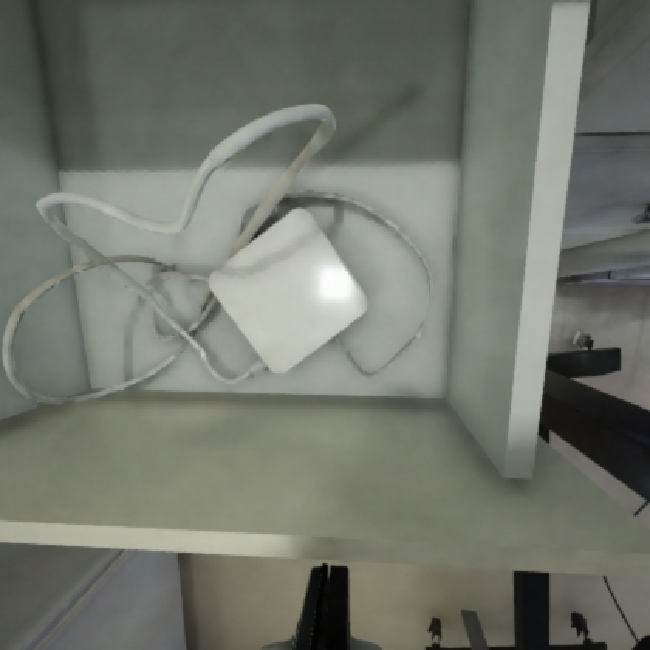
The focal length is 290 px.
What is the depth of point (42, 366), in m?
0.202
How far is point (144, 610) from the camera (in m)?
0.877
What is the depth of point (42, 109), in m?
0.199
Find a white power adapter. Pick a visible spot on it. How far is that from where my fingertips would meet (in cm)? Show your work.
Where the fingertips would meet: at (329, 587), depth ≈ 11.6 cm
White power adapter: at (285, 313), depth ≈ 18.7 cm
Forward = object depth - fingertip depth = 18.7 - 11.6 = 7.1 cm
Right of the fingertips ≈ -3.4 cm
Down from the fingertips ≈ -11.6 cm
Total distance = √(forward² + right² + down²) = √(7.1² + (-3.4)² + (-11.6)²) = 14.0 cm
